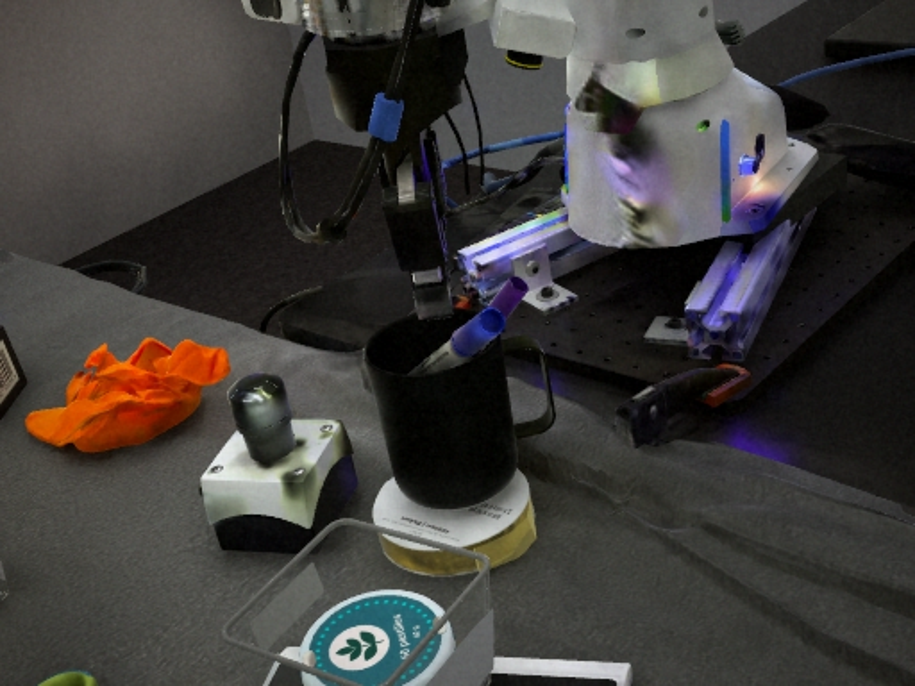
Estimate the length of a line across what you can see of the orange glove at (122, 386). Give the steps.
True span ≈ 8.2 cm
Edges: (89, 353), (166, 430)
Span in the image = √((166 - 89)² + (430 - 353)²) = 109 px
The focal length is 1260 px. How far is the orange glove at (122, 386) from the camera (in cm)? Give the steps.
Distance from the camera = focal length · true span / span in the image = 1260 · 8.2 / 109 = 94.8 cm
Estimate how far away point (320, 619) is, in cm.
63.6
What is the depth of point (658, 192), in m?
0.924
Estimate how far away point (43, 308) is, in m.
1.214
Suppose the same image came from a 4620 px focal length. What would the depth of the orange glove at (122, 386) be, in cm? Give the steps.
Distance from the camera = focal length · true span / span in the image = 4620 · 8.2 / 109 = 347.6 cm
